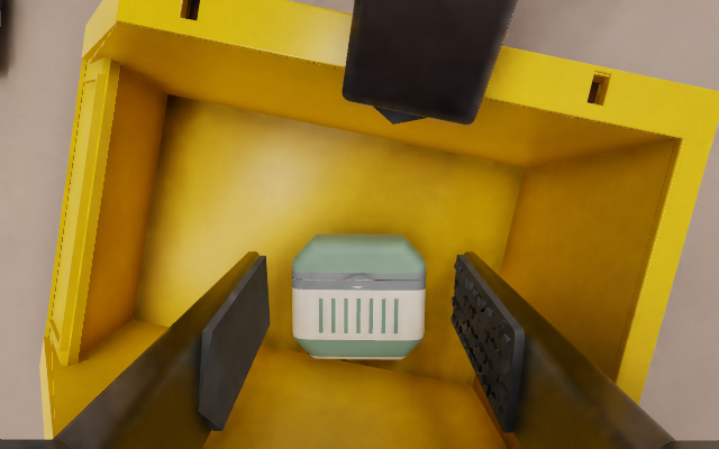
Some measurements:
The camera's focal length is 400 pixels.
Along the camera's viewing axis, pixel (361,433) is 11.7 cm out.
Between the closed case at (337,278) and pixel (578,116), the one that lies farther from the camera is the closed case at (337,278).
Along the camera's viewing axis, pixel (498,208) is 15.3 cm out.
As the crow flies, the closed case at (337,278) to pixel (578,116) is 8.4 cm.
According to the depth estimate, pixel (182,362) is 7.2 cm from the camera.
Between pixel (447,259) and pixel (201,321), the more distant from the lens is pixel (447,259).
